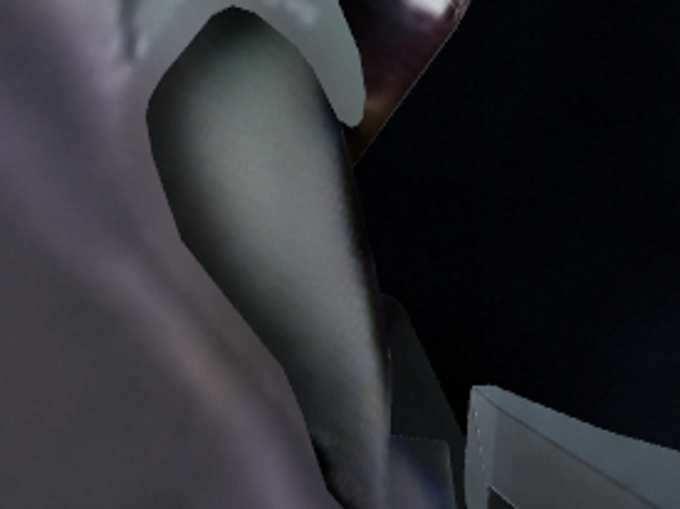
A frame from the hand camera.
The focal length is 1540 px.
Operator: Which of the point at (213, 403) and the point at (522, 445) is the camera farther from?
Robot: The point at (213, 403).
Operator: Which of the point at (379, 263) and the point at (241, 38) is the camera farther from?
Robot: The point at (379, 263).
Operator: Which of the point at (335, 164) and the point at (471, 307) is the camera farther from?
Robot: The point at (471, 307).
